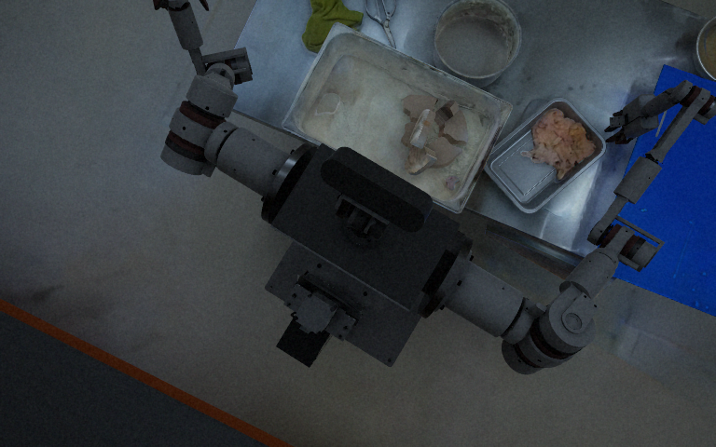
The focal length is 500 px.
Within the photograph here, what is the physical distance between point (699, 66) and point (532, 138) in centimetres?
48.7

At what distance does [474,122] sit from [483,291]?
70.2cm

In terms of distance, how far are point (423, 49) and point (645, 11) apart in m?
0.657

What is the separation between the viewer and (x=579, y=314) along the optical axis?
0.825 meters

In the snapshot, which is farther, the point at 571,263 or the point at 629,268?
the point at 571,263

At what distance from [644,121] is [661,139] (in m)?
0.112

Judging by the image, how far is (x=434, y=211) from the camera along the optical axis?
0.819 m

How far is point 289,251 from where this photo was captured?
6.187 feet

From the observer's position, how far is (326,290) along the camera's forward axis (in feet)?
3.540

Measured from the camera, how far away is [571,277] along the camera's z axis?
3.391 feet

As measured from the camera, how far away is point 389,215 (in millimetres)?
662

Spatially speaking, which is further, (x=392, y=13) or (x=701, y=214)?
(x=392, y=13)

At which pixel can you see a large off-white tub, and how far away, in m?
[486,103], 1.344 m

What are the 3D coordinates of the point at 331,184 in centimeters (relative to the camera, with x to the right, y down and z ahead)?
(-3.6, -5.2, 67.3)

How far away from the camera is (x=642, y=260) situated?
42.58 inches

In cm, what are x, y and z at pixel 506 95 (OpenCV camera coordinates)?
(43.4, -37.4, 145.9)

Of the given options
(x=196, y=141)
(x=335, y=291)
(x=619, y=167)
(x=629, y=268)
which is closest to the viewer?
(x=196, y=141)

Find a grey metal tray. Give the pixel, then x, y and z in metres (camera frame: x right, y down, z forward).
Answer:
[535,182], at (0.507, -0.116, 1.426)

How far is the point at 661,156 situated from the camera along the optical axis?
1.095m
